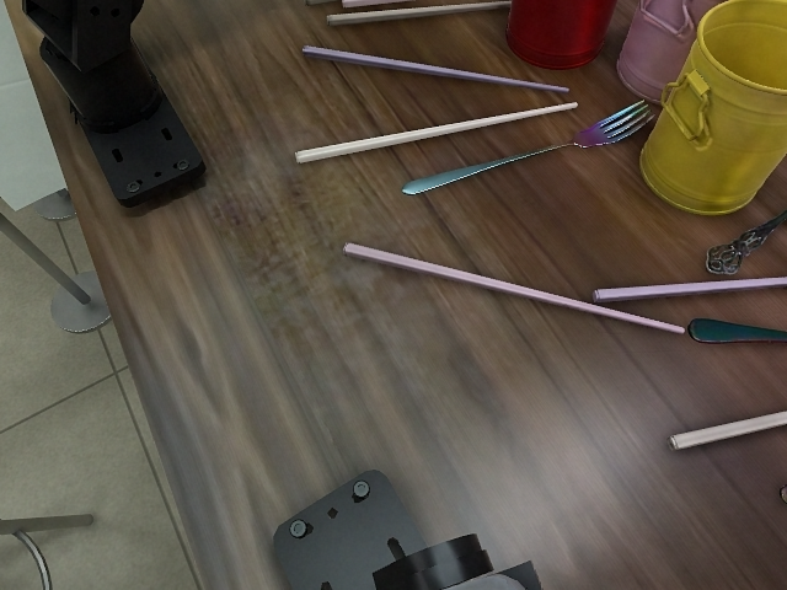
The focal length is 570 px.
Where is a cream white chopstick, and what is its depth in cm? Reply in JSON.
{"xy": [360, 144], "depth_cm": 45.8}
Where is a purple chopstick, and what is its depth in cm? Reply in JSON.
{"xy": [417, 68], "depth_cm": 49.9}
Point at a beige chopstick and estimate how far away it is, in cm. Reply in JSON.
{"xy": [469, 7], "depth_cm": 53.6}
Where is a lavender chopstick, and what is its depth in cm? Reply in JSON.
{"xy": [646, 290], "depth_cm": 38.6}
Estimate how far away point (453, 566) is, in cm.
18.8
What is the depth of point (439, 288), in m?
0.401
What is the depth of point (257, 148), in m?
0.469
